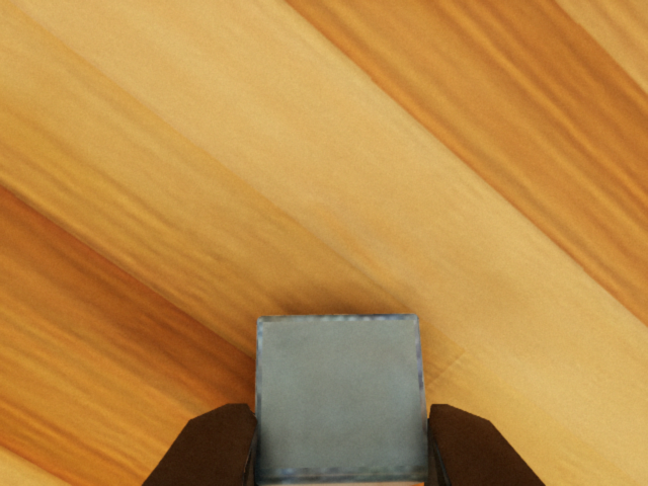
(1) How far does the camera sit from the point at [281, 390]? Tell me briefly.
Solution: Roughly 100 millimetres from the viewpoint.
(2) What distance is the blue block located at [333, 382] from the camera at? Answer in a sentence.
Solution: I'd say 100 millimetres.
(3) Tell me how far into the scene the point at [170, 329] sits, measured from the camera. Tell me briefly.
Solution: About 125 millimetres.
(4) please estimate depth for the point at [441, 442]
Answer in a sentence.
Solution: The depth is 91 millimetres.
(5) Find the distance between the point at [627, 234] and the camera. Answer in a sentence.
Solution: The point at [627, 234] sits about 116 millimetres away.
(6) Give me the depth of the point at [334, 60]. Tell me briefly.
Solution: Roughly 104 millimetres.
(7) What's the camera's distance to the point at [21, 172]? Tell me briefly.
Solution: Roughly 112 millimetres.
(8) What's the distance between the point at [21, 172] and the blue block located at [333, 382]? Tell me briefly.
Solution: Around 71 millimetres, point to point.
